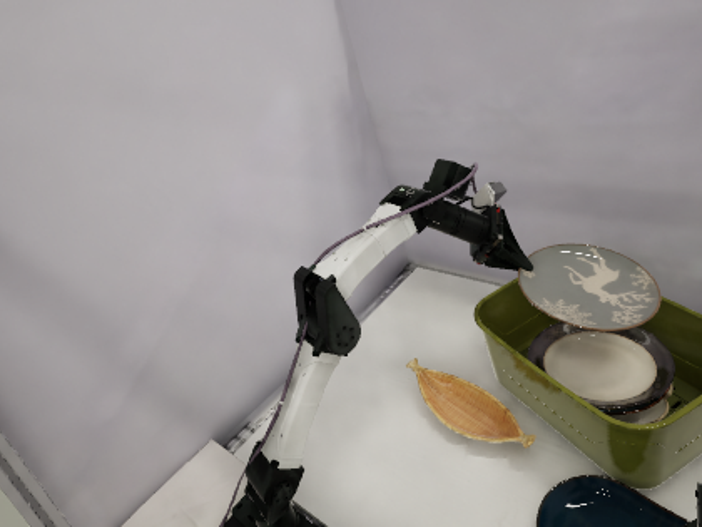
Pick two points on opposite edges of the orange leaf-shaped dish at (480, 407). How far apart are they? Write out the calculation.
Actual size: about 24.5 cm
Edges: (418, 384), (532, 441)
Size in pixels = sqrt((532 - 418)^2 + (441 - 384)^2) = 127 px
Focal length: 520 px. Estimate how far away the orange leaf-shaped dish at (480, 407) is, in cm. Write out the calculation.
Depth = focal length * actual size / size in pixels = 520 * 24.5 / 127 = 100.3 cm
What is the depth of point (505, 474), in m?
0.882
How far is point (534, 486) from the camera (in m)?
0.852
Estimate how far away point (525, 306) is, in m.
1.081
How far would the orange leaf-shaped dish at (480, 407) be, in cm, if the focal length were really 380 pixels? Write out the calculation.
Depth = focal length * actual size / size in pixels = 380 * 24.5 / 127 = 73.3 cm
